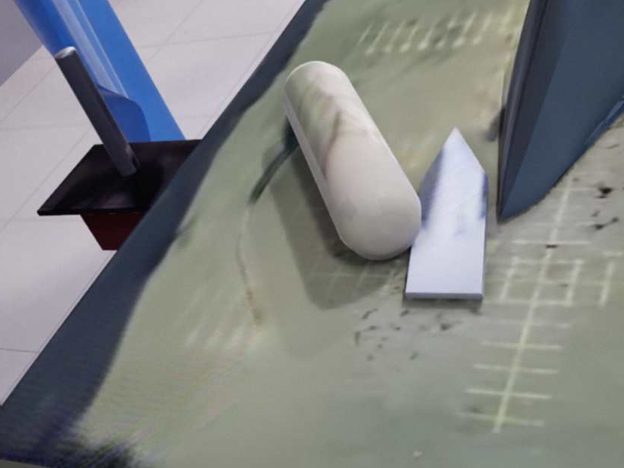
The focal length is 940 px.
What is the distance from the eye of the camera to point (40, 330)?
80.88 inches

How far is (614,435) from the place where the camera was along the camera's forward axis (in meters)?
0.280

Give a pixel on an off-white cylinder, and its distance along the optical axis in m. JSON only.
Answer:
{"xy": [353, 145], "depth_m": 0.384}

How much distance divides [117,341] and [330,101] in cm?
13.9

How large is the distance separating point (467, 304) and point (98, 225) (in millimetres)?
278

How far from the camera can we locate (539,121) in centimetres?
36.3

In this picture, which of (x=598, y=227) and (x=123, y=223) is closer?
(x=598, y=227)

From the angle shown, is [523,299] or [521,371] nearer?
[521,371]

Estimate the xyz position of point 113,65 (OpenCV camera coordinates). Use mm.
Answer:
(-430, -364, 2042)

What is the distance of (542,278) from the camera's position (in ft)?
1.117

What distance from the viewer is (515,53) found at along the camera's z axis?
465mm

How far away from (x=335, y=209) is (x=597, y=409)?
129mm

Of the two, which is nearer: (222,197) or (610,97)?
(610,97)

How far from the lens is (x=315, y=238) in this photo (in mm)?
405

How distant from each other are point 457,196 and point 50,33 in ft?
3.248

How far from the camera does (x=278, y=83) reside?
1.724 ft

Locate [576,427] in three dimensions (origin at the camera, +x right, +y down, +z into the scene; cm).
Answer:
(8.2, 6.0, 28.7)

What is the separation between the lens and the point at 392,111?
46.2cm

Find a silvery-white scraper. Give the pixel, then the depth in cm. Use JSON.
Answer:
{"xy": [451, 178], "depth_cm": 39.6}
